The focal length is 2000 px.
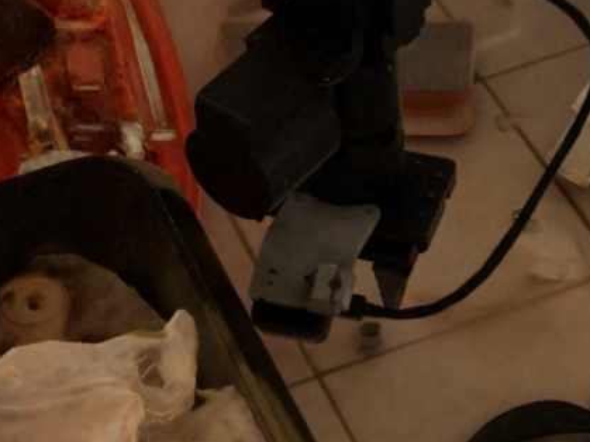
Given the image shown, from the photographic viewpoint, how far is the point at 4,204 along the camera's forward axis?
1029 millimetres

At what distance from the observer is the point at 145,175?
3.395ft

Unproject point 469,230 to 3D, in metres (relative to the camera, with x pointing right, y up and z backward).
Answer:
(0.111, -0.006, -1.265)

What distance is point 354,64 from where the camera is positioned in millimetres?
989

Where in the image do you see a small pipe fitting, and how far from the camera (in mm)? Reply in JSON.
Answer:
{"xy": [124, 137], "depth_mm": 1302}

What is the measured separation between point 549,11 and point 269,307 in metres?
0.435

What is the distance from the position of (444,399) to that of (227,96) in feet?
0.901

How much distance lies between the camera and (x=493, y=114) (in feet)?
4.398

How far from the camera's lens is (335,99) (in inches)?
40.87

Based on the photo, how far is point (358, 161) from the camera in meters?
1.067

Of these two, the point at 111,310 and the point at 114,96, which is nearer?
the point at 111,310

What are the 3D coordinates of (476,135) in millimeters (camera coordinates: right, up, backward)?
(121, 57, -1327)

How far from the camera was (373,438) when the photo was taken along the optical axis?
1152 millimetres

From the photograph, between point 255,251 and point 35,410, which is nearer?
point 35,410

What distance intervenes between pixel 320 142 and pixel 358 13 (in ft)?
0.238

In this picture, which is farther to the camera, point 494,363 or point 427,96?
point 427,96

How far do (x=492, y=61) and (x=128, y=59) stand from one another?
0.836ft

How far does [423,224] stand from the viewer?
1.089m
